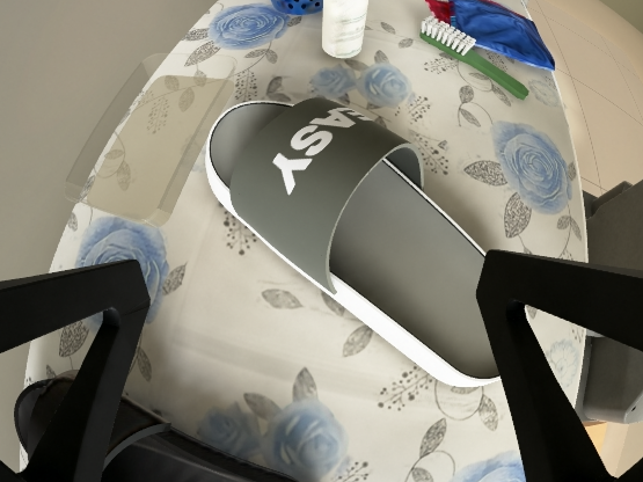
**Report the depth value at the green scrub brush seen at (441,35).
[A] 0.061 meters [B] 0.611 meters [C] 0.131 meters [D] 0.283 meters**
[D] 0.283 meters

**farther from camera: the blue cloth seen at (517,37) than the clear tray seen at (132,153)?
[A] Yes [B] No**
[A] Yes

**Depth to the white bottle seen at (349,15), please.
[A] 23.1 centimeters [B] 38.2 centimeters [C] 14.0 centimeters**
[A] 23.1 centimeters

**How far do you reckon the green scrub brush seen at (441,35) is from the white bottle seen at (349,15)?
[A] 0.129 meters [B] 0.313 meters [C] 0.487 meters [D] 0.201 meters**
[A] 0.129 meters

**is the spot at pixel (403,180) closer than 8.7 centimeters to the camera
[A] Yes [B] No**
[B] No

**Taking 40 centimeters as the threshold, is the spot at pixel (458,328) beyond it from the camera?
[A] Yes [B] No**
[B] No

